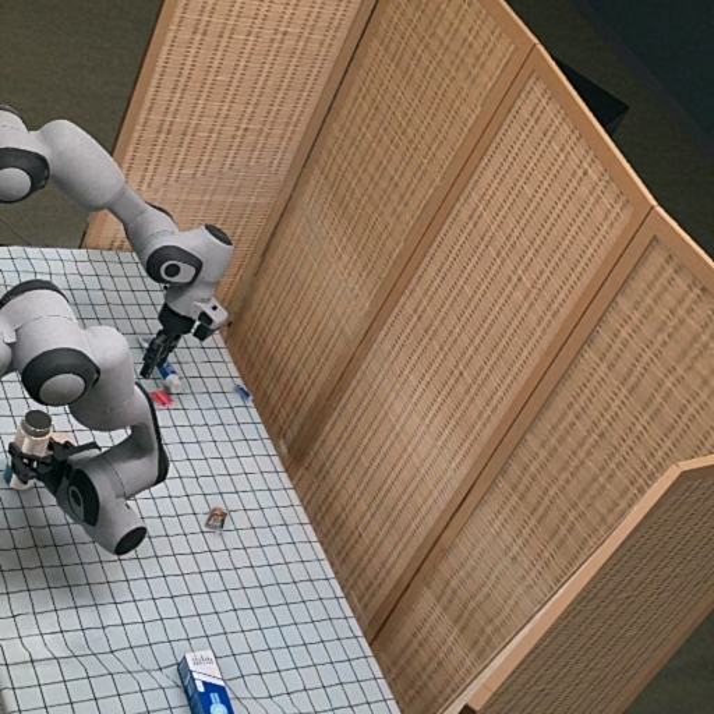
In terms of depth, which comes first from the camera: the surface at column 202, row 367 or the surface at column 675, row 232?
1. the surface at column 675, row 232 2. the surface at column 202, row 367
1. the surface at column 675, row 232
From the camera, how far is the surface at column 538, row 110?
1. 9 ft 2. 19 ft
1. 9 ft
the surface at column 20, row 675 or the surface at column 313, row 69 nearer to camera
1. the surface at column 20, row 675 2. the surface at column 313, row 69
1. the surface at column 20, row 675
Need depth of the surface at column 205, row 300 from the camera.
1. 66 ft 2. 17 ft 3. 9 ft 4. 34 ft
3. 9 ft
How much distance separates the camera from the surface at column 670, row 314?
1. 8 ft 2. 5 ft
1. 8 ft
how far between the surface at column 538, row 110 and the surface at column 313, row 69
1. 5 ft 2. 2 ft
2. 2 ft
The surface at column 205, row 300 to the surface at column 675, row 232, how far?
1. 3 ft 2. 2 ft
1. 3 ft
